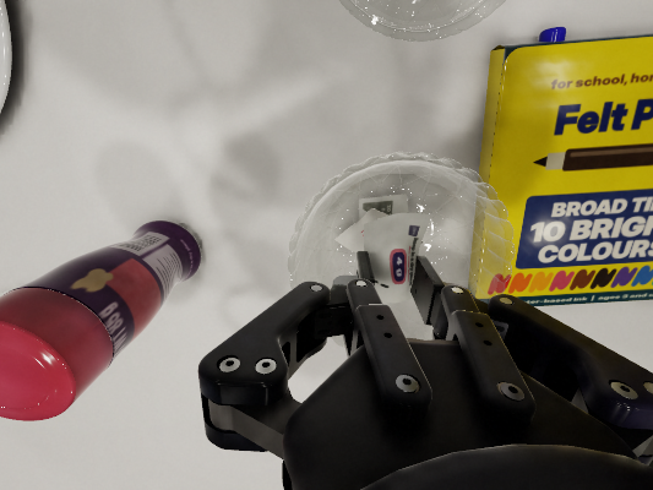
Give the depth of the spot at pixel [344, 304] relative to the camera. A rough figure will do.
Answer:
Approximately 12 centimeters
For this image, is the bottle at [172, 250] less than 30 centimeters away from the camera? Return a boolean.
Answer:
True
Please compare the spot at pixel [373, 82] and the spot at pixel [17, 364] and say which is nearer to the camera.
Answer:
The spot at pixel [17, 364]
Need depth of the spot at pixel [257, 184] from the camera. A rough figure will do.
Answer:
Approximately 21 centimeters
Checking: how far is the spot at pixel [53, 37] from my camera right now? A rough figure will do.
Answer:
Approximately 18 centimeters
What is the depth value of the spot at pixel [92, 450]? A rough figure will do.
Answer:
Approximately 32 centimeters
What is the depth value of the spot at pixel [191, 270]? A rough figure will do.
Answer:
Approximately 22 centimeters
From the spot at pixel [191, 270], how far is the spot at pixel [373, 82]? A rough figure will do.
Answer:
Approximately 17 centimeters
